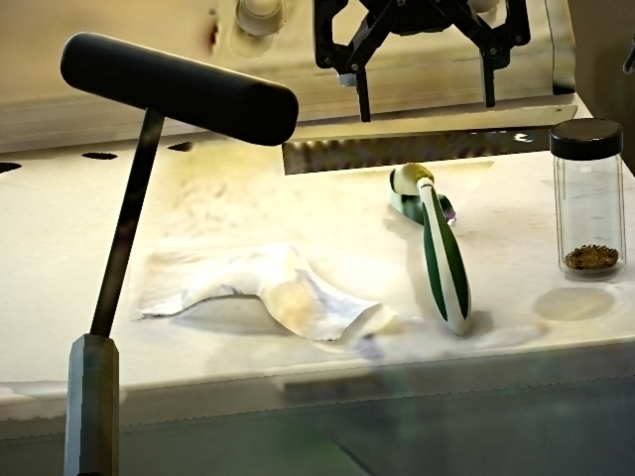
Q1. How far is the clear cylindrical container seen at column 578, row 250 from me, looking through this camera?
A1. 1.75 m

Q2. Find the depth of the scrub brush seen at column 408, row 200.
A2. 1.90 m

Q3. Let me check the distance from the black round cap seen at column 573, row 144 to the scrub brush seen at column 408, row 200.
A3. 0.21 m

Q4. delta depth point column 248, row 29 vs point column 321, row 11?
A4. 0.42 m

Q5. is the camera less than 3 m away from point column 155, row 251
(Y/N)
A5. Y

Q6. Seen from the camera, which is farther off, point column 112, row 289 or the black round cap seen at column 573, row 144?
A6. the black round cap seen at column 573, row 144

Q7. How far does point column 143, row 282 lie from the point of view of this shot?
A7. 1.81 m

